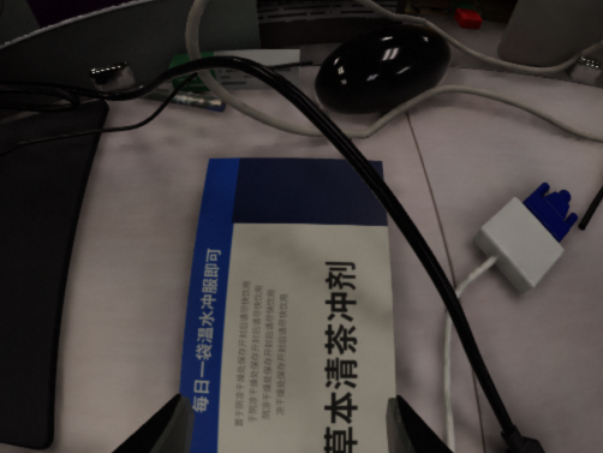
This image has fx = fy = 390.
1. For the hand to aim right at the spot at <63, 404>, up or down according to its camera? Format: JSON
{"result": "down"}
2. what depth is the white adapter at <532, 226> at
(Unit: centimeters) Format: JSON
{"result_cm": 20.8}
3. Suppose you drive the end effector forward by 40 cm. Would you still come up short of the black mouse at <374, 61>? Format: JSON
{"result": false}
